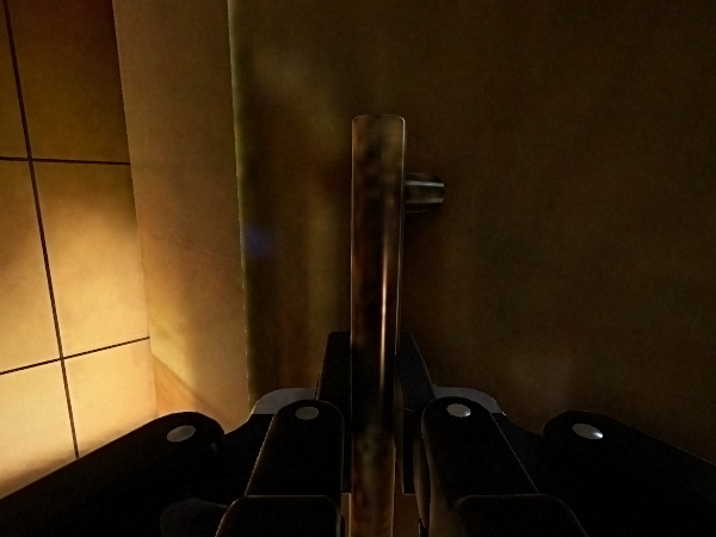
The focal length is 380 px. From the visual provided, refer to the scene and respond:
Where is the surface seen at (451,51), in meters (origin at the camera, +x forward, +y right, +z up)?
(0.088, 0.022, 0.051)

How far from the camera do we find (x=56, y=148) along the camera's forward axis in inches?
25.34

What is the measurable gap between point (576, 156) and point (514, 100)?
0.018m

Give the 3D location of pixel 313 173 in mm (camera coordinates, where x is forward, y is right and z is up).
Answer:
(132, -16, 33)

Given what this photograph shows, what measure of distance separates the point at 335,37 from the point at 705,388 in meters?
0.122

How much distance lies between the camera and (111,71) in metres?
0.678

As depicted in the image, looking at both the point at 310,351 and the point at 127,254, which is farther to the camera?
the point at 127,254

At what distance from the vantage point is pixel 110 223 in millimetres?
718

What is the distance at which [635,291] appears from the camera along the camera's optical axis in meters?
0.070

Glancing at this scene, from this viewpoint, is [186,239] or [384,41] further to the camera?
[186,239]

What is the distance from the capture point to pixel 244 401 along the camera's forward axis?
0.437m

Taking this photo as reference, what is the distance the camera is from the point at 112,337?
75.5cm

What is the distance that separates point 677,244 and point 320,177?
0.319 feet

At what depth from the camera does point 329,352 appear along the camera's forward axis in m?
0.091

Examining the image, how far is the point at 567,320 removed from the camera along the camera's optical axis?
79 millimetres

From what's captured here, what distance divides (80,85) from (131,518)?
82.4 centimetres

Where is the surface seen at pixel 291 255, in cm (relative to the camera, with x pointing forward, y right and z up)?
(14.9, -2.6, 0.5)

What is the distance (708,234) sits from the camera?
6.1cm

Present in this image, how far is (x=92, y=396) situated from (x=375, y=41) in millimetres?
893

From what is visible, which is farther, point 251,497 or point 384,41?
point 384,41

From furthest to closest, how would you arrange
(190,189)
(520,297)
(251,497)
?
1. (190,189)
2. (520,297)
3. (251,497)

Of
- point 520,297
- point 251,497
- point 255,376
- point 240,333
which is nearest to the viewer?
point 251,497

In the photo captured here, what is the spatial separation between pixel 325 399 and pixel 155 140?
56.1cm
